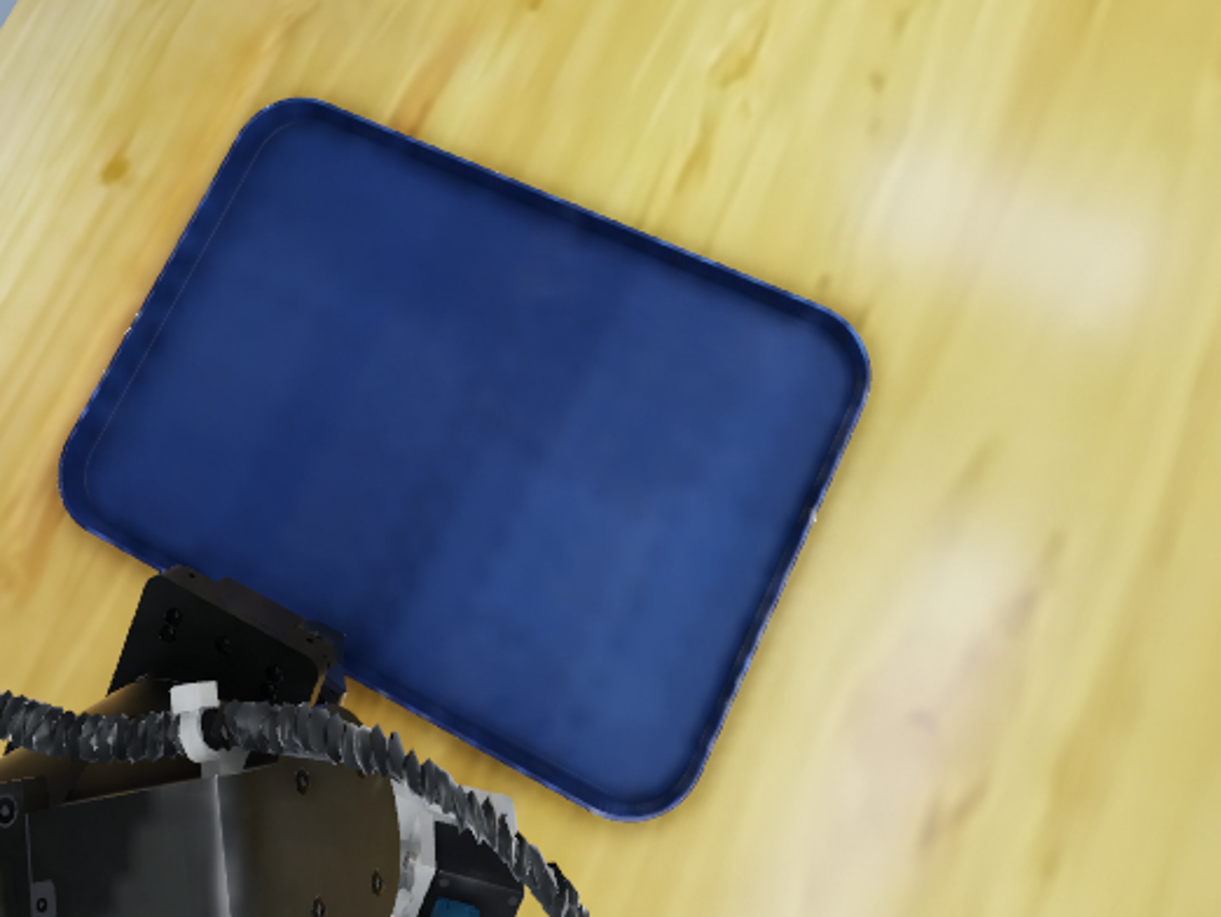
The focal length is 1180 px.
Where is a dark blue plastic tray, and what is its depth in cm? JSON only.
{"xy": [433, 499], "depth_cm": 49.1}
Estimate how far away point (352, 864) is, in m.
0.268
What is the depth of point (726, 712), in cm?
43.9
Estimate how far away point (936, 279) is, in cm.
48.1
